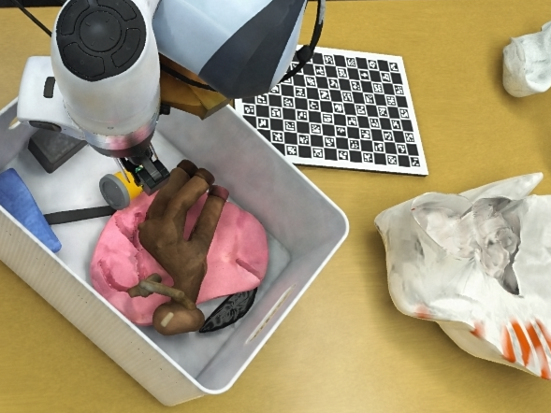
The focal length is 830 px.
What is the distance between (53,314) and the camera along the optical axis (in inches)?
39.25

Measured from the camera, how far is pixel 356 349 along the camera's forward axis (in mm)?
1141

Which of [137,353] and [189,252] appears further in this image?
[189,252]

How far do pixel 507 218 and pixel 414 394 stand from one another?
0.33m

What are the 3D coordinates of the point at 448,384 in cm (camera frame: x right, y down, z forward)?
(24.7, 25.5, 118.0)

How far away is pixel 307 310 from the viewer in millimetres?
1132

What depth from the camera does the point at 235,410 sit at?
1.04m

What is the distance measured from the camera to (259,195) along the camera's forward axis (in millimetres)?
1095

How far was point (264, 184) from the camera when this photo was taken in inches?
42.18

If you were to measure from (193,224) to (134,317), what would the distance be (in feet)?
0.47

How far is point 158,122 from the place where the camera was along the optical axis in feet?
3.66

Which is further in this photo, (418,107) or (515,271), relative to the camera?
(418,107)

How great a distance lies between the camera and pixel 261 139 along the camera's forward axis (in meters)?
1.01

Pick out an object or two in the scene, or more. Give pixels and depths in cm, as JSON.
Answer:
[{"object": "black pouch", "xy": [238, 301], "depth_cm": 107.9}, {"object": "brown plush toy", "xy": [170, 218], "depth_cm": 102.2}, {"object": "black utensil", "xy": [105, 211], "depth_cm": 105.9}, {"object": "white plastic bag", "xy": [504, 252], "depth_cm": 125.9}]

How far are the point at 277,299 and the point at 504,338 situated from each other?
335 mm

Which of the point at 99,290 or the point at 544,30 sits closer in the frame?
the point at 99,290

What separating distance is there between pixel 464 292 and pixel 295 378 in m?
0.26

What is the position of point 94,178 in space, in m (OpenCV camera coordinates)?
(-0.235, -0.037, 1.075)
